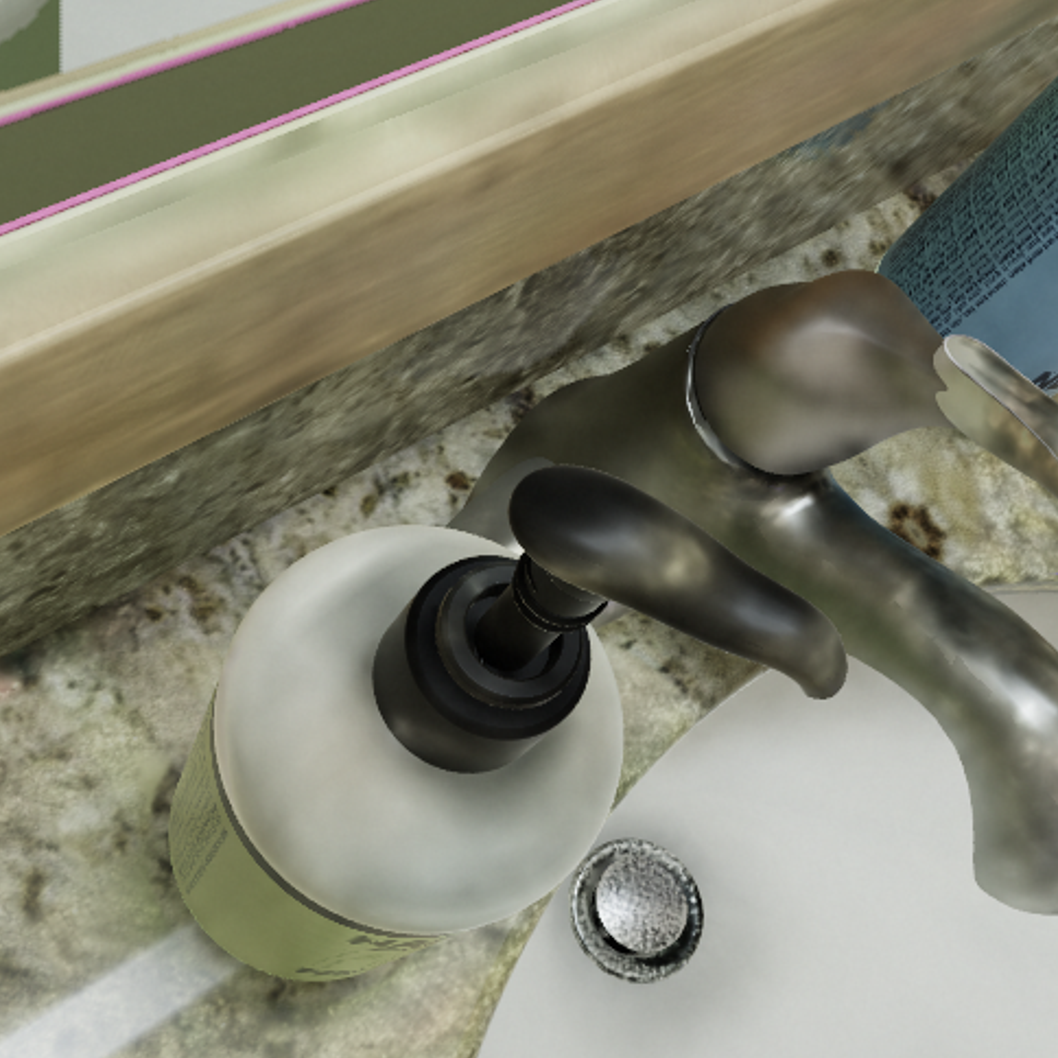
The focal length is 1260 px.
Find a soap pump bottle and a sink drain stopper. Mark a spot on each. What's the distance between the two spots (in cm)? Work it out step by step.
Soap pump bottle: pixel (372, 866), depth ≈ 18.5 cm
Sink drain stopper: pixel (635, 906), depth ≈ 48.2 cm
Difference across the image ≈ 11.6 cm
Depth difference = 48.2 - 18.5 = 29.7 cm
Straight-line distance = sqrt(difference across the image^2 + depth difference^2) = sqrt(11.6^2 + 29.7^2) = 31.9 cm
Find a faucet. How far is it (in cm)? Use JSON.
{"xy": [792, 353], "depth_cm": 26.9}
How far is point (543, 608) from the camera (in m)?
0.15
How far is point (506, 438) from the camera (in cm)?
35.6
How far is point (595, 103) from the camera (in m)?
0.21
